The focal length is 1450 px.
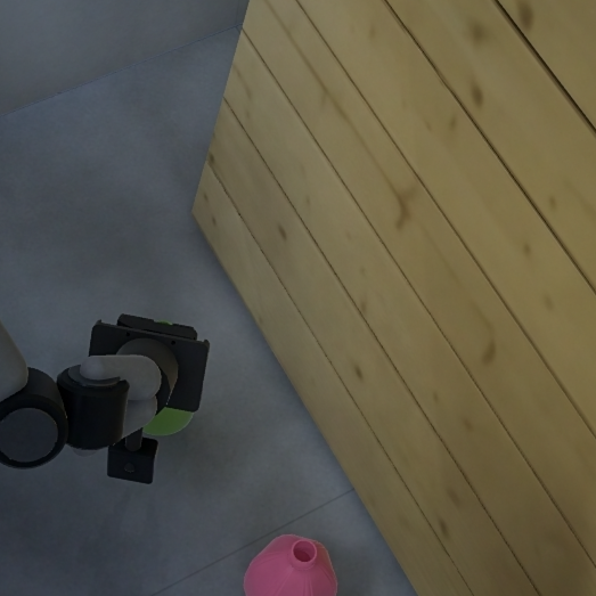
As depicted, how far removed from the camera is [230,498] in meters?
1.46

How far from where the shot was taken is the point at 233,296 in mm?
1586

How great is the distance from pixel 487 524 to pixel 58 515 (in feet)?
1.43

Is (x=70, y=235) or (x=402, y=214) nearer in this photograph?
(x=402, y=214)

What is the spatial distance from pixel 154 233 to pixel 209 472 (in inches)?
11.61

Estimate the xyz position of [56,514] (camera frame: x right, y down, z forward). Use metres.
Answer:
(-0.238, 0.213, 1.427)

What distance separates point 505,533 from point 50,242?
0.63 meters

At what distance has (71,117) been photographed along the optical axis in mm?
1680

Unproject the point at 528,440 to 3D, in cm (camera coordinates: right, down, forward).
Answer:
(18.5, 11.5, 116.1)

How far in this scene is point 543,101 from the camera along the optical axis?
3.313ft

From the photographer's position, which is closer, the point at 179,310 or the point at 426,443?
the point at 426,443

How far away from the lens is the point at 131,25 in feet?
5.48

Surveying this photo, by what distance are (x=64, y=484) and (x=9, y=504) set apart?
0.06 meters

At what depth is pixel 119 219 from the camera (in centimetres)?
161.7

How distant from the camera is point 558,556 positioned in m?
1.18

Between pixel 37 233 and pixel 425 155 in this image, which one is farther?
pixel 37 233

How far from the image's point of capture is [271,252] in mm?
1462

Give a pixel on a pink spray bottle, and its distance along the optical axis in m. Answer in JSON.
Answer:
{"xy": [286, 584], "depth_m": 1.303}
